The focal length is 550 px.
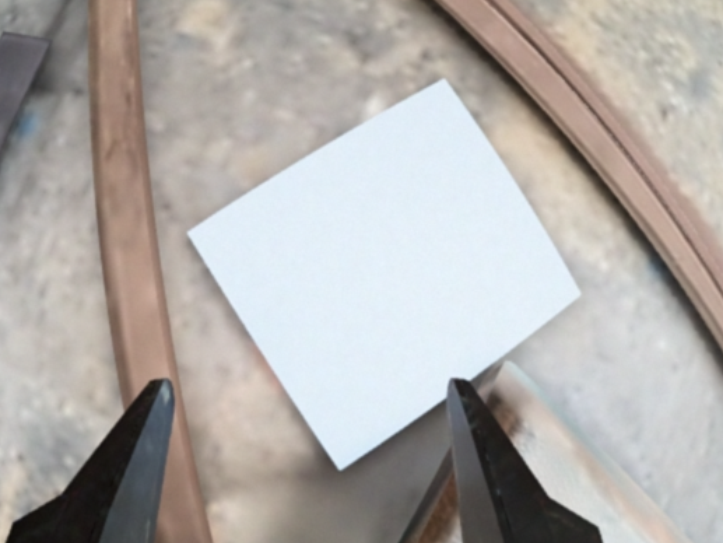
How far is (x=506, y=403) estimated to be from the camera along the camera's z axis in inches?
8.16

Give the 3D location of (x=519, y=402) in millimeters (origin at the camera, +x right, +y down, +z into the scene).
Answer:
(65, 52, 213)

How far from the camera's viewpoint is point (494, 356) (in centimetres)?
22.7

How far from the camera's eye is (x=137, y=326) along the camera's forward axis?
0.222 meters

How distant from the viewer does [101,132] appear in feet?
0.763

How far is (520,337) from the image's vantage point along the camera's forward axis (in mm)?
229

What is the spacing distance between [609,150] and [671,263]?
65 millimetres

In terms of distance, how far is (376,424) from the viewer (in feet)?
0.718

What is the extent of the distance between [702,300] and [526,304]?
0.104 meters

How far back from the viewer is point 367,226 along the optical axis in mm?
229

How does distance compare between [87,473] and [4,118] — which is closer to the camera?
[87,473]

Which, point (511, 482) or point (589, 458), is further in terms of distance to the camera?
point (589, 458)

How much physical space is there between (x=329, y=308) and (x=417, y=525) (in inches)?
3.83

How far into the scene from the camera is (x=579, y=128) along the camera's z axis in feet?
0.809

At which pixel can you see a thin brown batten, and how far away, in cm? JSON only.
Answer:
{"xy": [126, 160], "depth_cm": 23.1}

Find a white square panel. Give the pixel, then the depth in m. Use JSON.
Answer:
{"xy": [418, 305], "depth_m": 0.227}

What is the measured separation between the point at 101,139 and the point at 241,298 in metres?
0.105

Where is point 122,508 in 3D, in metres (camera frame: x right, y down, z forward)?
(-0.030, 0.030, 0.060)

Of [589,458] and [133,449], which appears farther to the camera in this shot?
[589,458]
